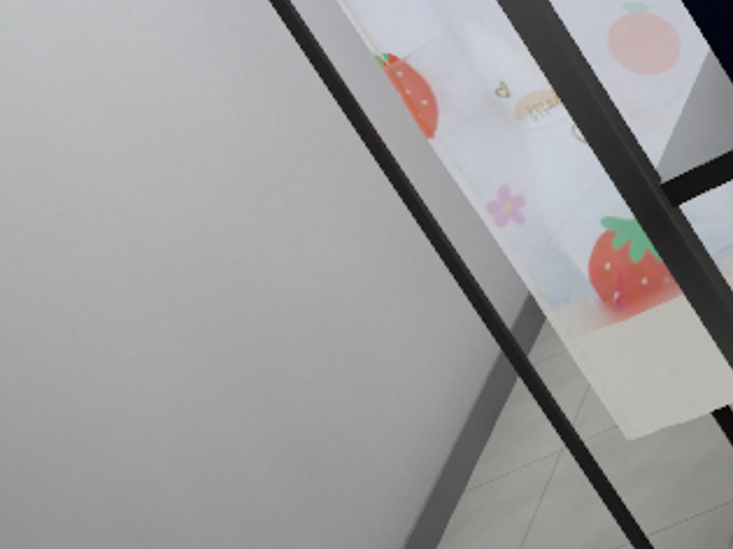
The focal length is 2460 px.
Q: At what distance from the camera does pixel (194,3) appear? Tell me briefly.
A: Maybe 5.77 metres.
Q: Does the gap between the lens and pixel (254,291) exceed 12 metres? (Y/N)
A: N
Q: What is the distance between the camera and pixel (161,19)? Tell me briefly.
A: Its depth is about 5.62 metres.
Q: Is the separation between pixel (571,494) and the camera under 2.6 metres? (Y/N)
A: N
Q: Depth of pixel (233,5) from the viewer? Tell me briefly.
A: Around 5.92 metres.
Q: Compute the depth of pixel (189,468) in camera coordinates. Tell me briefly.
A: It's roughly 4.99 metres from the lens.
